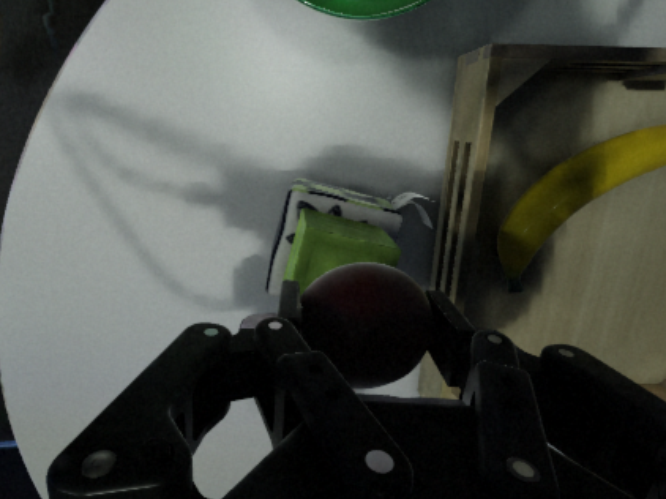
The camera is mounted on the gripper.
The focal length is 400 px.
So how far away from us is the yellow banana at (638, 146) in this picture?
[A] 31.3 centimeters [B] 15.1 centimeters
[A]
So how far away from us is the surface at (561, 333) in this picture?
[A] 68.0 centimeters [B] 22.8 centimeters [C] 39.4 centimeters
[C]
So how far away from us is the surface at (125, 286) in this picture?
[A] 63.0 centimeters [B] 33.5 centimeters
[B]
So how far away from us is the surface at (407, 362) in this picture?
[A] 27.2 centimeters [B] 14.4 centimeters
[B]
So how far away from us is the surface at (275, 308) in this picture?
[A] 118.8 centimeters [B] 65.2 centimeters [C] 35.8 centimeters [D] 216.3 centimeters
[C]
